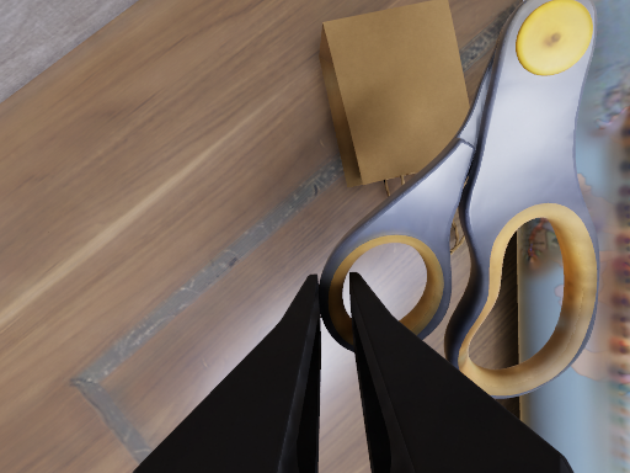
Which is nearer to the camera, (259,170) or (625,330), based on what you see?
(625,330)

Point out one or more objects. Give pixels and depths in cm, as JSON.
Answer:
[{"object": "brown paper bag", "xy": [386, 64], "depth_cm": 27.8}, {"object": "scissors", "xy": [507, 126], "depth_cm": 7.9}]

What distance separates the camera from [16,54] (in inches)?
11.78

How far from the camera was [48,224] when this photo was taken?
1.075 feet

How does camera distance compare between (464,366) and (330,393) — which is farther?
(330,393)

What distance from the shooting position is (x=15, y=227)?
327 millimetres

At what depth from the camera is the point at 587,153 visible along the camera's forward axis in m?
0.233

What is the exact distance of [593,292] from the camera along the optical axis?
0.300ft

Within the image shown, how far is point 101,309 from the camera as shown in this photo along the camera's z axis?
32.8 cm

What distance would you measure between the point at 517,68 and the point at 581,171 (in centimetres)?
22.3

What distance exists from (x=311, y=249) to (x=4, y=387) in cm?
32.8

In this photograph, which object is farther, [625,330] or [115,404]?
[115,404]

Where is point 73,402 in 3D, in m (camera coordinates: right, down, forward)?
(-0.237, 0.162, 0.328)

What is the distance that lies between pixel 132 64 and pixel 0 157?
0.161 meters

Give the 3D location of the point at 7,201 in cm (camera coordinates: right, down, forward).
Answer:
(-30.7, -3.6, 32.7)

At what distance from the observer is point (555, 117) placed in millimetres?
77

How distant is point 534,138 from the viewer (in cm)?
7.9

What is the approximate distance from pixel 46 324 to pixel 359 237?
1.219 ft
